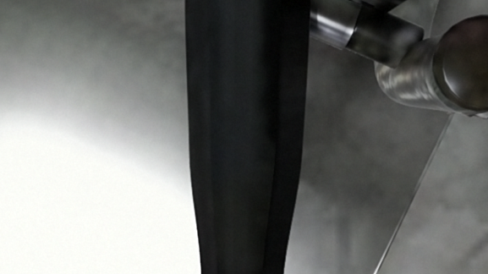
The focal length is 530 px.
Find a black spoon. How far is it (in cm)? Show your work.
Position in the image: (250, 166)
Opposite edges: (188, 140), (303, 142)
Size in pixels = √((303 − 188)² + (142 − 140)²) = 115 px
Physical size ≈ 2.3 cm
Depth = focal length × physical size ÷ size in pixels = 530 × 2.3 ÷ 115 = 10.6 cm
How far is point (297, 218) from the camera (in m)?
0.183
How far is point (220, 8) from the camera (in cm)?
9.9
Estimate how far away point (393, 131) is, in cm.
18.1
